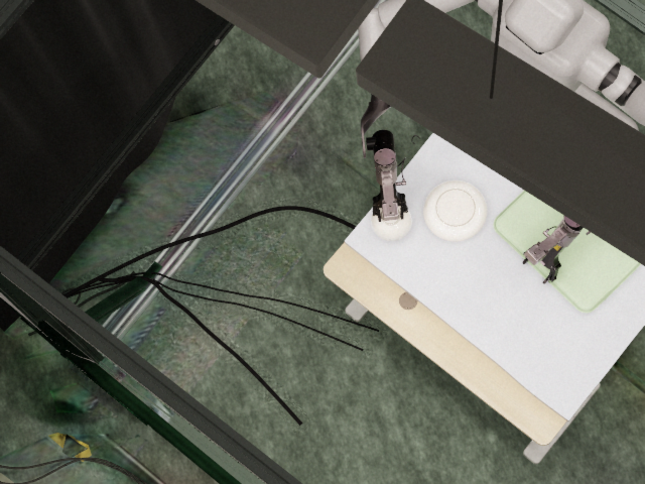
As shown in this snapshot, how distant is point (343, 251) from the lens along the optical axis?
14.484 feet

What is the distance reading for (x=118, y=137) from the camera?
4.158 meters

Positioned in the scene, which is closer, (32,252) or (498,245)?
(32,252)

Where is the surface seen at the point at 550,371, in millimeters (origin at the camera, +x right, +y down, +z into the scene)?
(620, 352, 4261)

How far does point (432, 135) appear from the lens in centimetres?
446.7

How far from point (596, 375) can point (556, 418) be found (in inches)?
6.26

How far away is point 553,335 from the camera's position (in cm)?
428.8

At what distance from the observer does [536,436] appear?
4.237 meters

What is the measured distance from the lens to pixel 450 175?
174.51 inches

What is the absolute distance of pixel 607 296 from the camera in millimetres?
4301

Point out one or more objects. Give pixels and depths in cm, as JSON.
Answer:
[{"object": "white plate", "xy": [463, 202], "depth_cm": 437.8}]

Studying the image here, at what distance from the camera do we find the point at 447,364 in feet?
14.130

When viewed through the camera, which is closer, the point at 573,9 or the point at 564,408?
the point at 573,9

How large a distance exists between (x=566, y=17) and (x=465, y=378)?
43.49 inches

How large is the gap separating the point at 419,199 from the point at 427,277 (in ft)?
0.755

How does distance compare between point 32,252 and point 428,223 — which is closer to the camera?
point 32,252

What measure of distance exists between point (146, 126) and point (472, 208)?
36.65 inches

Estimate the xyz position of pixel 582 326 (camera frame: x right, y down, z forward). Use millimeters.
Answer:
(710, 230, 4290)
